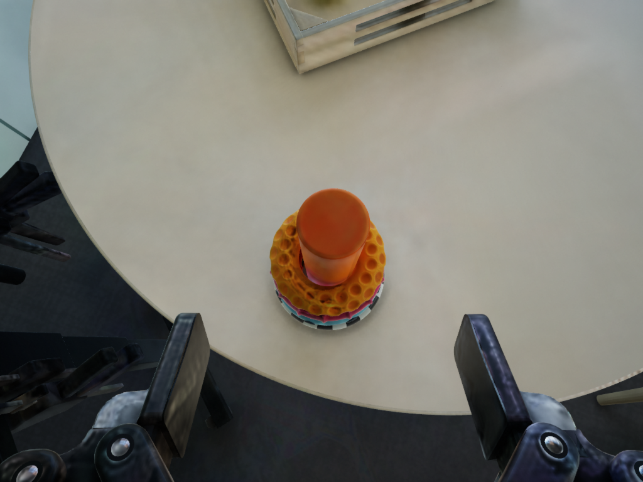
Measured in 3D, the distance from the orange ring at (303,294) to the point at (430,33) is 35.3 cm.
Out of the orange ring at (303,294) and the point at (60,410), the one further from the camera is the point at (60,410).
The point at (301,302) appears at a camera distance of 30.2 cm.
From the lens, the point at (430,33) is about 47.0 cm away.
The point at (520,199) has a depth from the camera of 42.4 cm.
